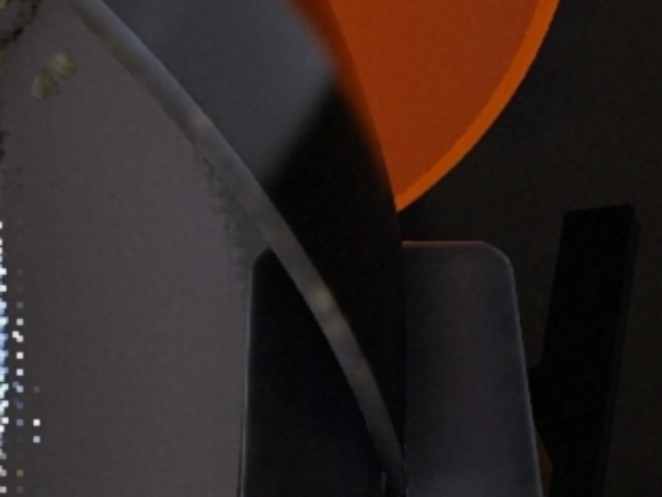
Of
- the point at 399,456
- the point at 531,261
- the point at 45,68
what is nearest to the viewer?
the point at 399,456

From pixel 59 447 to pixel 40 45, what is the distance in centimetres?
3.5

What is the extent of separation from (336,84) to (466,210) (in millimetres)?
1472

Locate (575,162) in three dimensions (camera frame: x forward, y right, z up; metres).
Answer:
(1.468, 0.224, 0.079)

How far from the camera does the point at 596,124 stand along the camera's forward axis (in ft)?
4.690

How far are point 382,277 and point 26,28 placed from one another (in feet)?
0.239

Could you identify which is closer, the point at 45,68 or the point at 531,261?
the point at 45,68

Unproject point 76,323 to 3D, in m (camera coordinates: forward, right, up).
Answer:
(0.143, -0.023, -0.007)

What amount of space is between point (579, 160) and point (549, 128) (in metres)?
0.045

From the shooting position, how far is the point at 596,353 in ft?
2.132

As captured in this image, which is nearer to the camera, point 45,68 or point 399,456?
point 399,456

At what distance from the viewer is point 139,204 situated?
138mm

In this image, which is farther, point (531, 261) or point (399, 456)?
point (531, 261)

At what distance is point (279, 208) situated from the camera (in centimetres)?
6.6

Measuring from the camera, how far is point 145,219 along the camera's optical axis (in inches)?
5.40

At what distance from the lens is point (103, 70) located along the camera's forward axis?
0.137 metres

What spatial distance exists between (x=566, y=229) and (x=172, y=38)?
0.656 m

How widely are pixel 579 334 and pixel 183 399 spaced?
539 millimetres

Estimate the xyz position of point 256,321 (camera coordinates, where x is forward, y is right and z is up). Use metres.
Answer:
(0.083, -0.004, -0.004)

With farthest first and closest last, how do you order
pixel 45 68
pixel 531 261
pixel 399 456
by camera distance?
pixel 531 261 → pixel 45 68 → pixel 399 456

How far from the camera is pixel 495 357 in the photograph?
0.081 m

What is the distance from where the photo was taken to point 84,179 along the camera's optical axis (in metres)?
0.142

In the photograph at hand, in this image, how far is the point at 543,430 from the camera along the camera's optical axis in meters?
0.631
